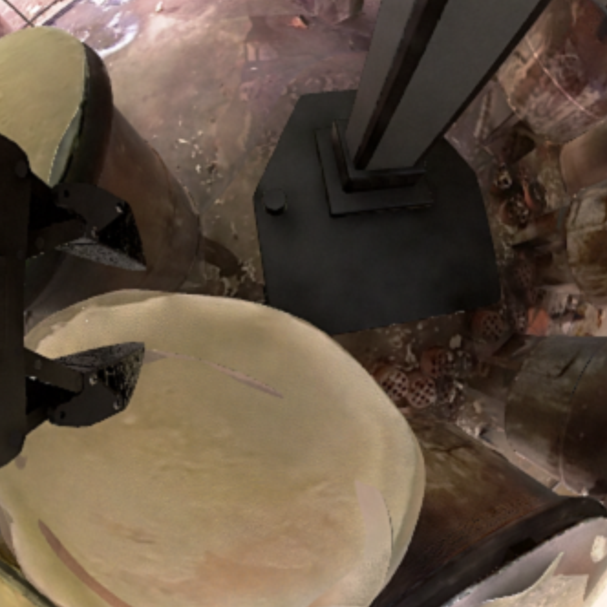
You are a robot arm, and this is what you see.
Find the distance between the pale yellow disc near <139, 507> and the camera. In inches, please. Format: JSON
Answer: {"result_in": 8.0}
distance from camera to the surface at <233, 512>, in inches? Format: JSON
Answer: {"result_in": 8.3}
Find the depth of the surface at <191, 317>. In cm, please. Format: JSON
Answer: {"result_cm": 22.7}
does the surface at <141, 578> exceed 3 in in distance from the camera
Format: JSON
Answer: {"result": true}
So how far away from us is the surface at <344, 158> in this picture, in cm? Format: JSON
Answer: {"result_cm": 62.8}
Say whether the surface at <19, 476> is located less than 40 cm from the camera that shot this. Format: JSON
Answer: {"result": true}
